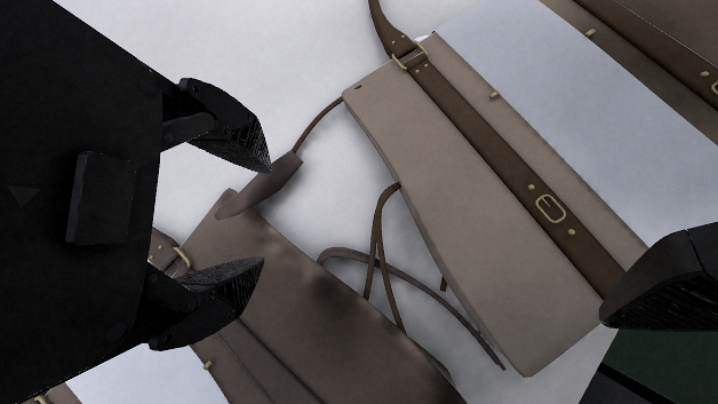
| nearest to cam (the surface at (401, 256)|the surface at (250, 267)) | surface at (250, 267) |
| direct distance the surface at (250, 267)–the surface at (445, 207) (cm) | 18.0 |
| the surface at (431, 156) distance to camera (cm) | 25.2 |
